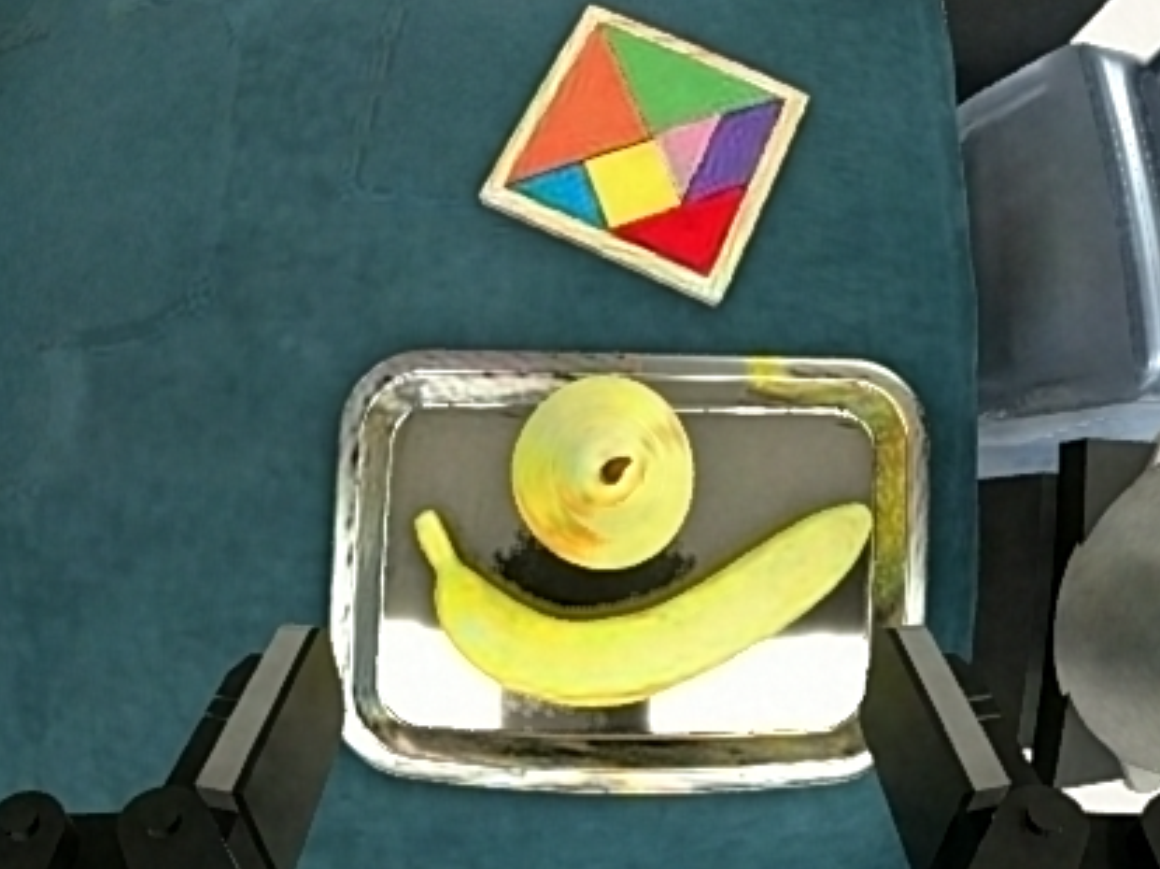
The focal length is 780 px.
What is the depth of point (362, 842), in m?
0.301
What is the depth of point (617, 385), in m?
0.293
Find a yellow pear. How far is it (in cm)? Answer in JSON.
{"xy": [592, 466], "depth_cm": 23.3}
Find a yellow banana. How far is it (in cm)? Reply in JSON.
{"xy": [578, 671], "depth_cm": 28.6}
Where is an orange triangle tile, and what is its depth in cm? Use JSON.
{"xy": [601, 110], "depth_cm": 36.1}
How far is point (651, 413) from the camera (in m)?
0.279
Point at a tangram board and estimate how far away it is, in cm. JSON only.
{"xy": [612, 248], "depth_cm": 34.8}
